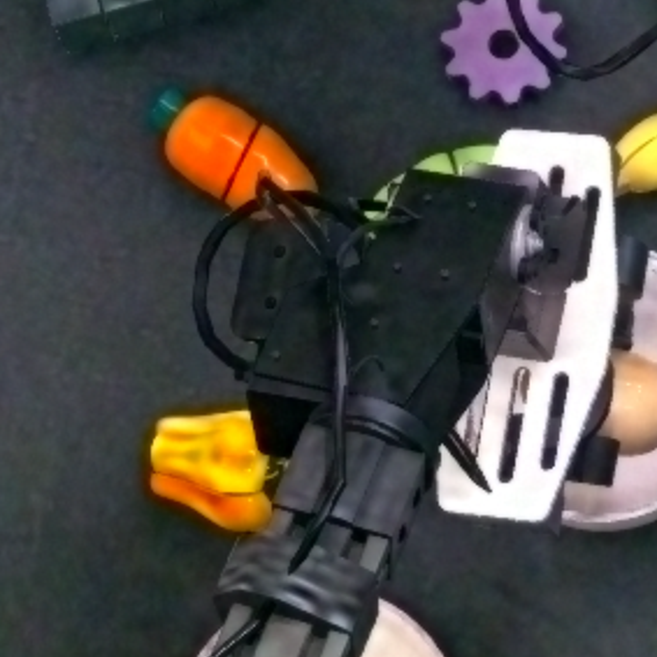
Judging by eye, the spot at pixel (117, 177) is 5.9 ft from the camera.
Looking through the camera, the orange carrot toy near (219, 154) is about 5.8 ft away.
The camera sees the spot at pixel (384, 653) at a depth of 5.7 ft.
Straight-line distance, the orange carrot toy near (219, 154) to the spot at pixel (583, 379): 0.9 ft.
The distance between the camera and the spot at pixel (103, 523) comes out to 5.8 ft.
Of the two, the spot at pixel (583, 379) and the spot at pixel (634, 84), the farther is the spot at pixel (634, 84).
